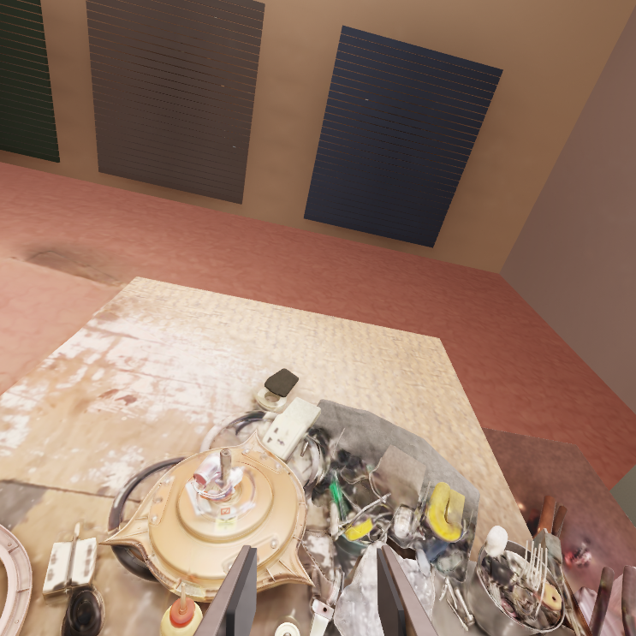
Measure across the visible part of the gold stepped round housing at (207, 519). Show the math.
True size ~ 26.6 cm
Edges: (118, 532), (307, 505)
Size in pixels = sqrt((307 - 118)**2 + (532 - 505)**2) = 191 px
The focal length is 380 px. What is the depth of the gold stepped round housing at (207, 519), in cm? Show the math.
Depth = focal length * true size / size in pixels = 380 * 26.6 / 191 = 52.9 cm
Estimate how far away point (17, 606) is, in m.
0.440
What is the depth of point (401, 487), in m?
0.595
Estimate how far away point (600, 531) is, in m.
1.105
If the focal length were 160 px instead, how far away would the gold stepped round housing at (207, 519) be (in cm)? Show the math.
Depth = focal length * true size / size in pixels = 160 * 26.6 / 191 = 22.3 cm
